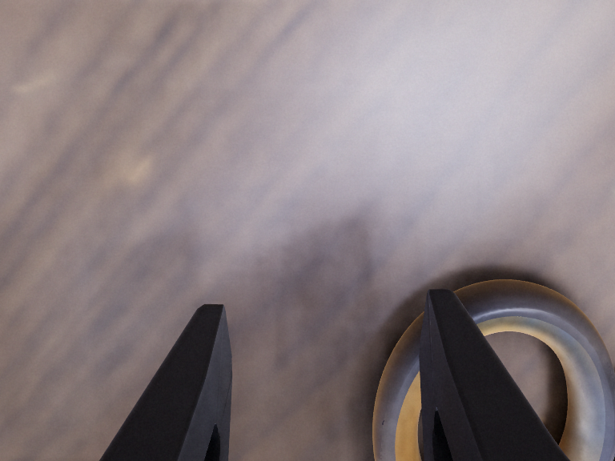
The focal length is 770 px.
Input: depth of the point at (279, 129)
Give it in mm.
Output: 125
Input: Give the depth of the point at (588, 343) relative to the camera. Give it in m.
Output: 0.120
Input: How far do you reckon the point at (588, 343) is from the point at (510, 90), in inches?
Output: 1.6
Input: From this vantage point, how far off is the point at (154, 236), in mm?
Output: 131
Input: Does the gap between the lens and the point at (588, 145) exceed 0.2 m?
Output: No.
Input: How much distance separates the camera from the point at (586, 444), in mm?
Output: 127
